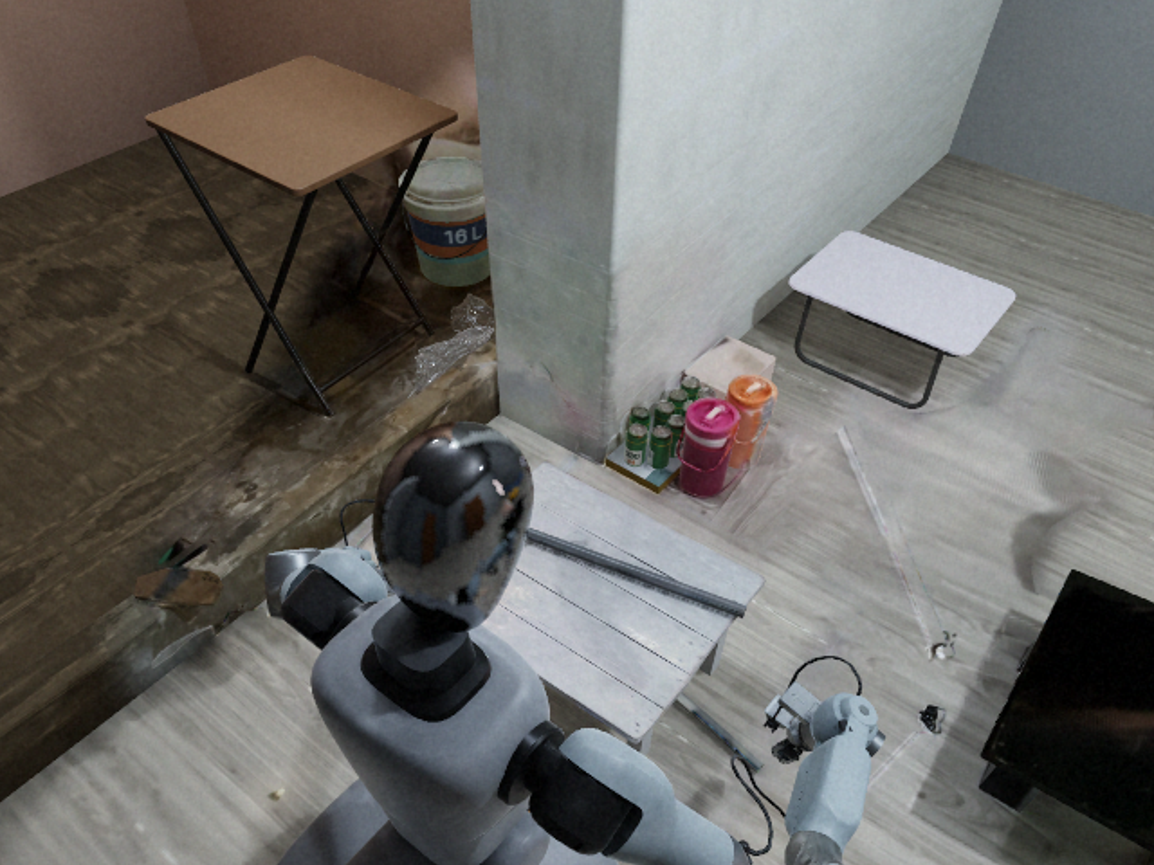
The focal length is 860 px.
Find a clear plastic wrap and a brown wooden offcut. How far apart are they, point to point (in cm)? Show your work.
Clear plastic wrap: pixel (475, 323), depth ≈ 257.6 cm
Brown wooden offcut: pixel (181, 586), depth ≈ 188.4 cm
Offset in the image plane ≈ 94.3 cm
Depth offset = 257.6 − 188.4 = 69.2 cm
Total distance = √(offset in the image plane² + depth offset²) = √(94.3² + 69.2²) = 117.0 cm
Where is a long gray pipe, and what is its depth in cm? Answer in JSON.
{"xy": [583, 554], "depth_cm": 180.2}
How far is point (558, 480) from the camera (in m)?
1.975
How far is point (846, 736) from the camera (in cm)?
127.2
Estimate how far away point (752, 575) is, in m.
1.801
